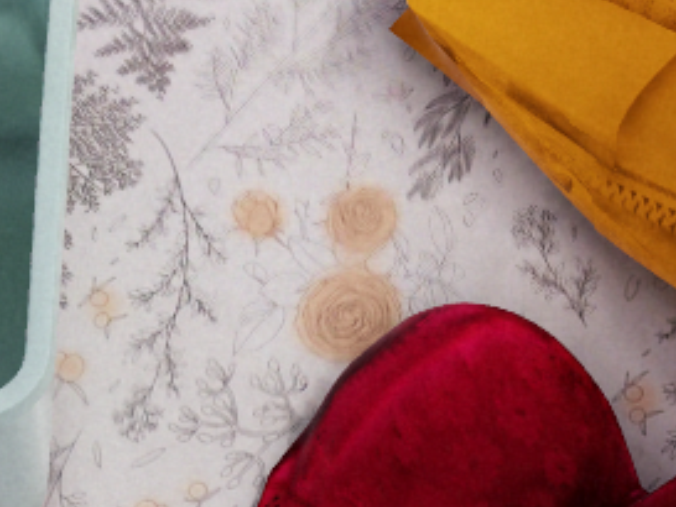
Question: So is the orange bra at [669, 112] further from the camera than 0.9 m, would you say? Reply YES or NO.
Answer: YES.

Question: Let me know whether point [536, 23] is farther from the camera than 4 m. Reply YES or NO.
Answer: NO.

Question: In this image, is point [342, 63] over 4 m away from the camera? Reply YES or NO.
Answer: NO.

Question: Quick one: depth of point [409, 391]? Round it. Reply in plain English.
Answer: Close to 1.8 m.

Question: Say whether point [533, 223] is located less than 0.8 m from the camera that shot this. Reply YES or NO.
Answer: NO.

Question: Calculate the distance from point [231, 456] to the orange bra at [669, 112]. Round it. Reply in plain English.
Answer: ~0.2 m

